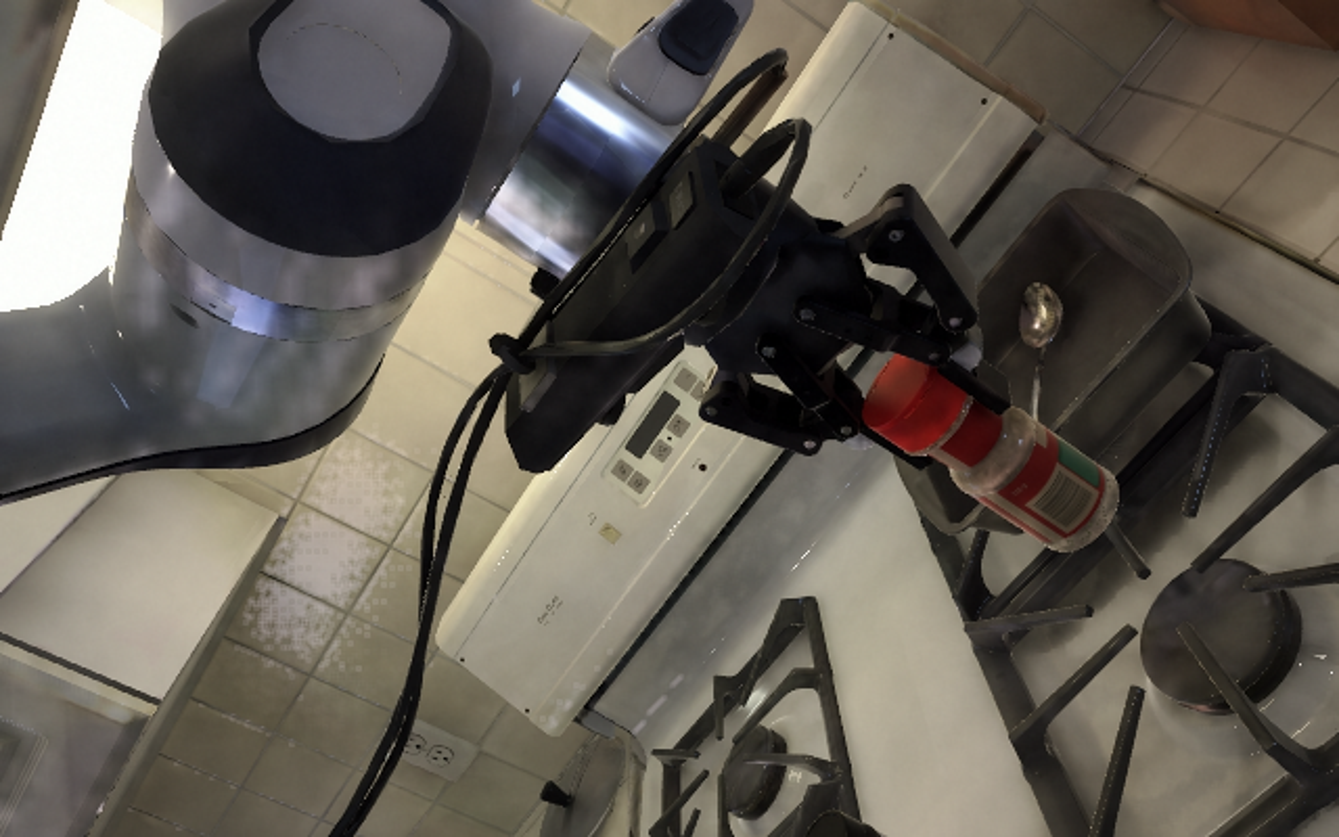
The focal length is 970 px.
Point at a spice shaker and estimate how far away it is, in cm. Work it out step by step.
Position in the image: (994, 459)
Edges: (878, 374), (1106, 526)
Apparent size = sqrt((1106 - 878)^2 + (526 - 374)^2) = 274 px
True size: about 12.2 cm
Distance from the camera = focal length * true size / apparent size = 970 * 12.2 / 274 = 43.2 cm
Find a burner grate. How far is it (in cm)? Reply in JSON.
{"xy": [1040, 597], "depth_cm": 63.3}
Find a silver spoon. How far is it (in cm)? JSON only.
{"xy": [1042, 302], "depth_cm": 73.9}
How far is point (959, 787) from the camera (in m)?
0.617
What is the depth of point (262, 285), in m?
0.278
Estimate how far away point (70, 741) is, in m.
0.802
